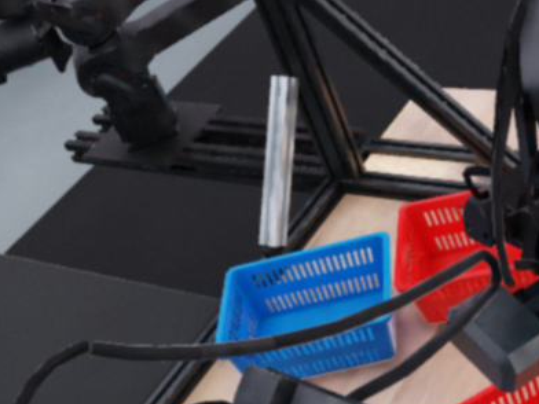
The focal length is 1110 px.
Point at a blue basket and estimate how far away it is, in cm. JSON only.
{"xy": [249, 296], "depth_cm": 102.7}
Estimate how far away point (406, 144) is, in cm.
117.1
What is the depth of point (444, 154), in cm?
113.4
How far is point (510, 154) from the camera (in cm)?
102.4
